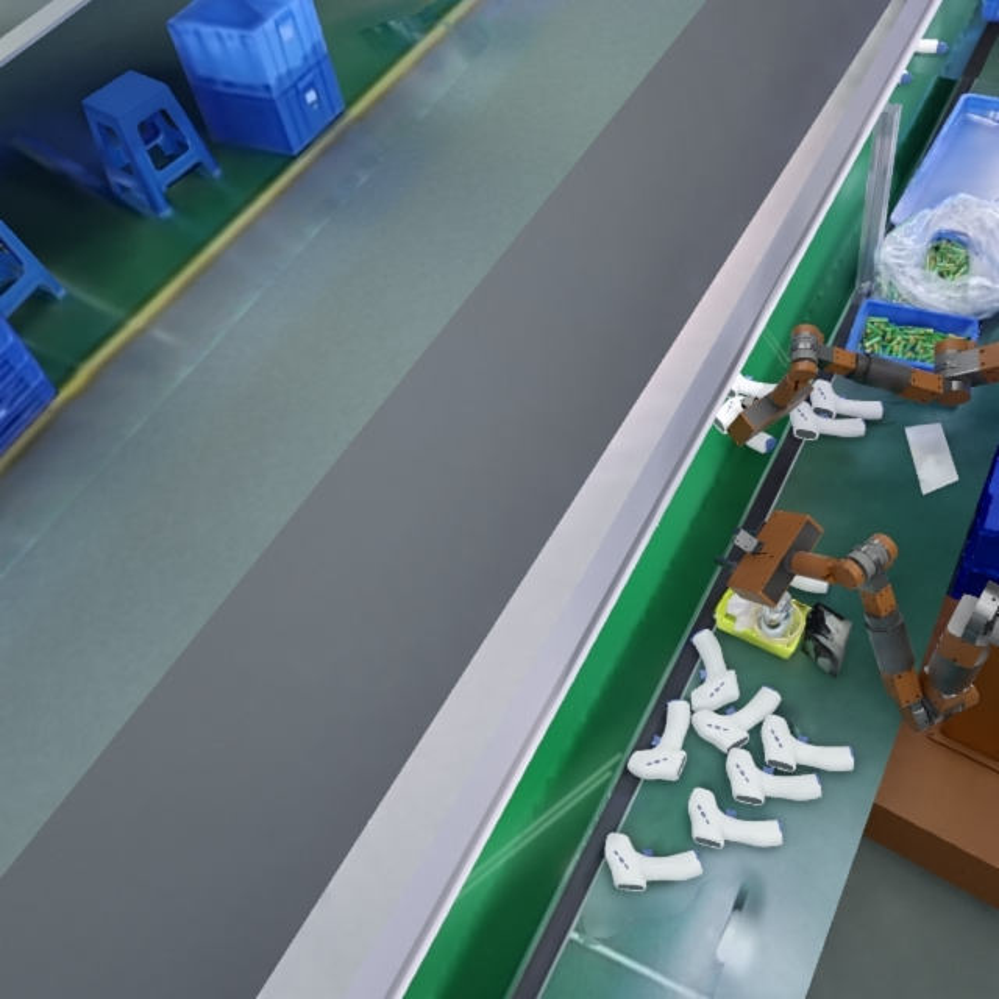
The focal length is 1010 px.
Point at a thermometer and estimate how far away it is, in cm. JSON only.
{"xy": [756, 792], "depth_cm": 165.9}
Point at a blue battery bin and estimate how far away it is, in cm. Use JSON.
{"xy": [909, 312], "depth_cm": 221.3}
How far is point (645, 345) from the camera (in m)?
1.62
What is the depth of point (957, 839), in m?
2.09
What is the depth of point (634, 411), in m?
1.65
